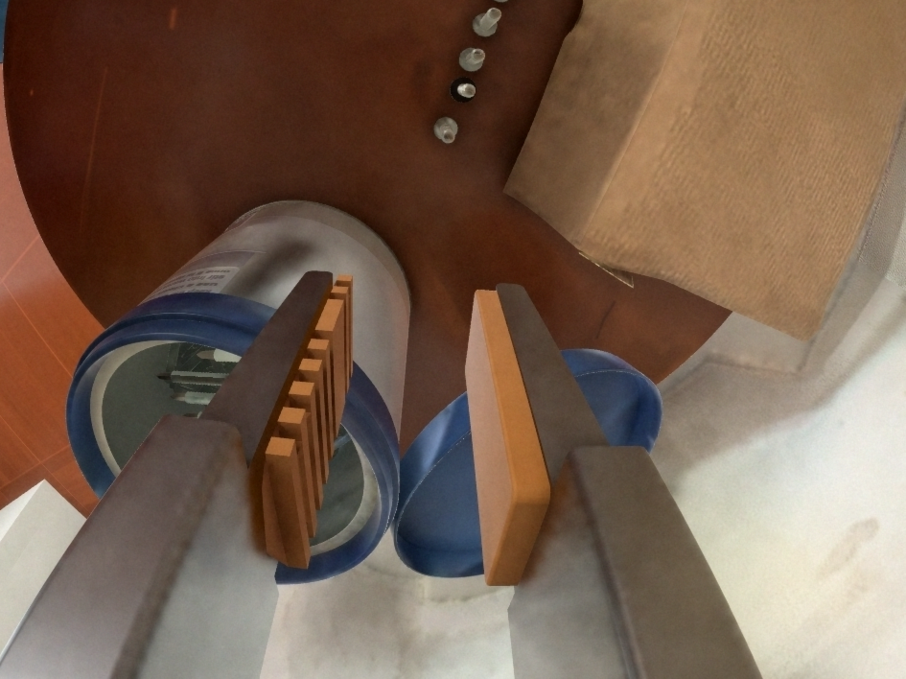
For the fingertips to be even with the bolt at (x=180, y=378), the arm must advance 120 mm.
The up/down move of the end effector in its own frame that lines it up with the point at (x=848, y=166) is 25 mm up.
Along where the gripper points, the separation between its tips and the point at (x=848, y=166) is 102 mm.
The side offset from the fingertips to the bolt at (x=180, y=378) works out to 121 mm left.
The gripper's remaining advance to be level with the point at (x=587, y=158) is 123 mm.
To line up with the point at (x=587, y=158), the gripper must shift right.
